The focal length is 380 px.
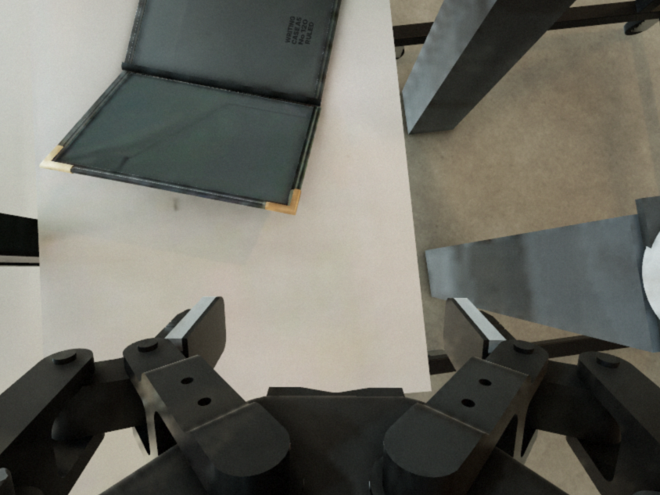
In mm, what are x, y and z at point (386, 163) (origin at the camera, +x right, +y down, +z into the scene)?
(63, -92, 420)

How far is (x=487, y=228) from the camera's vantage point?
1166mm

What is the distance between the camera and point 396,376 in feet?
1.337

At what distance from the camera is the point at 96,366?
104mm

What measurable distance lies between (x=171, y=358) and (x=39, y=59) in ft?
1.583

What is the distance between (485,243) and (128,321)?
61.4 centimetres

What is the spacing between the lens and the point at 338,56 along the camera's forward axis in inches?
16.74

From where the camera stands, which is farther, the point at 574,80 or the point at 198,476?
the point at 574,80

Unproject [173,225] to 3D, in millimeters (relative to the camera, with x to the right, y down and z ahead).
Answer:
(-168, -24, 410)

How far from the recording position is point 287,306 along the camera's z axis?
16.09 inches

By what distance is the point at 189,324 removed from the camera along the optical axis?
120 mm

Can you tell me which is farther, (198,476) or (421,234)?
(421,234)

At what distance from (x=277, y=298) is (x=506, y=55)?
0.691 metres

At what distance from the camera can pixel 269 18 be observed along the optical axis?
41.8cm

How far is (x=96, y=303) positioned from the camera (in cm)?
40.4

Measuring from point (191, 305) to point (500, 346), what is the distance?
0.360 m

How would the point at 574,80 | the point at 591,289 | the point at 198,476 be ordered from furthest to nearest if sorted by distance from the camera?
the point at 574,80, the point at 591,289, the point at 198,476

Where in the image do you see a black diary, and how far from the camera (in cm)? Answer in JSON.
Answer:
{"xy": [231, 19], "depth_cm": 41.7}
